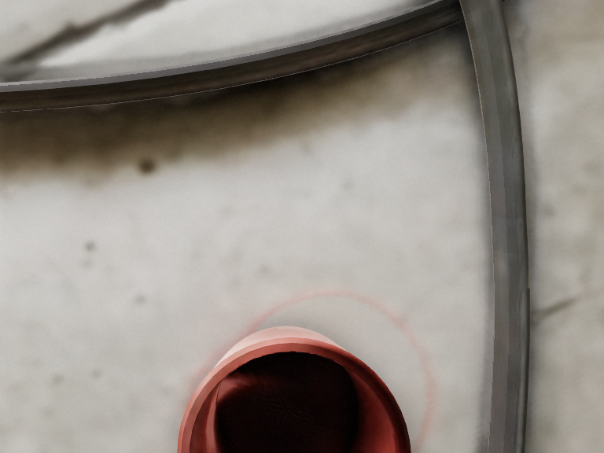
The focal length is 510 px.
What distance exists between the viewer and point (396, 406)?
8.8 centimetres

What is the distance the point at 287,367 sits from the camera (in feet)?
0.37

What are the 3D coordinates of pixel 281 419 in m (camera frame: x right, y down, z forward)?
(-0.005, 0.043, 0.112)

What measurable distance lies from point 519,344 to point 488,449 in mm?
25

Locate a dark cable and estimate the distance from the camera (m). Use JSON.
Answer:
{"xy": [505, 281], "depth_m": 0.111}

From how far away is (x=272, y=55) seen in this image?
11.0 cm

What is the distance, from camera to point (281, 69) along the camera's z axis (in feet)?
0.37

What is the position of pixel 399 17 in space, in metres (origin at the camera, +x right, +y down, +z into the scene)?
(0.022, -0.046, 0.113)

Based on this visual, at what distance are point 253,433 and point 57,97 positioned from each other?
0.276 feet

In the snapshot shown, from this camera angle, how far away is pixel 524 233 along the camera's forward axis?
0.364 ft

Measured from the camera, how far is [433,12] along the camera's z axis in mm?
114

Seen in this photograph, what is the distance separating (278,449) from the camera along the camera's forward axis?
0.11m

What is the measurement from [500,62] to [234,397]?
0.301ft

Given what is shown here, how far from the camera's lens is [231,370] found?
0.09 m

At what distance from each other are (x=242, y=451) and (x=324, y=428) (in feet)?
0.06
